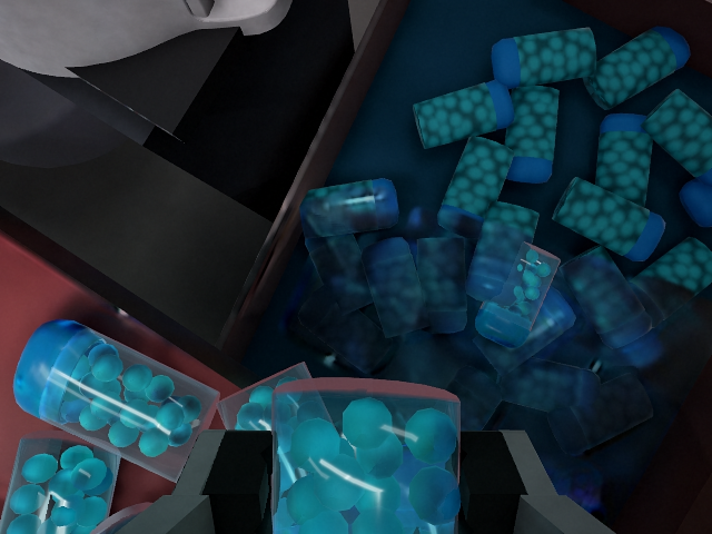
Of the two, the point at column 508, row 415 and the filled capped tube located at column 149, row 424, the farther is the point at column 508, row 415.
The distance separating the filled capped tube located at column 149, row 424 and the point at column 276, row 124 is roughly 19.4 centimetres.
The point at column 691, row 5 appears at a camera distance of 29.6 centimetres.
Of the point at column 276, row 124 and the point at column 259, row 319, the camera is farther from the point at column 259, row 319.
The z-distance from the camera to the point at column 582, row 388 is 31.7 centimetres.
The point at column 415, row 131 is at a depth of 35.6 centimetres.
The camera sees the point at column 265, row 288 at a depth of 33.0 centimetres.
